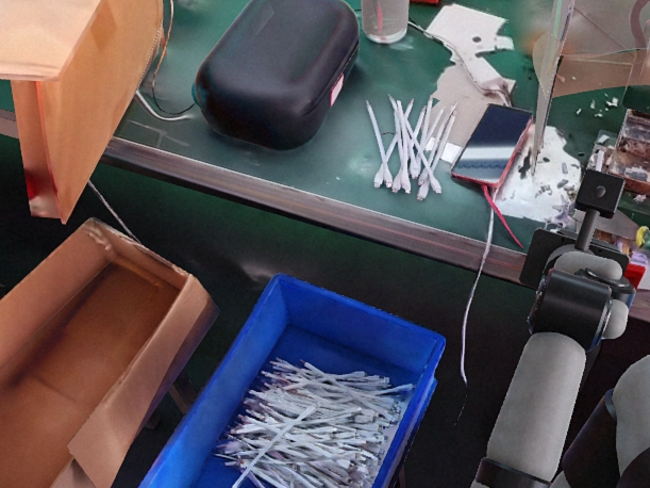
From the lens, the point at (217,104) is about 3.9 ft away.
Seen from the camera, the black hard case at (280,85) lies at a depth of 3.8 ft.
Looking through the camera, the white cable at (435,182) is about 3.8 ft away.
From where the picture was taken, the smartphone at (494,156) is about 3.9 ft away.
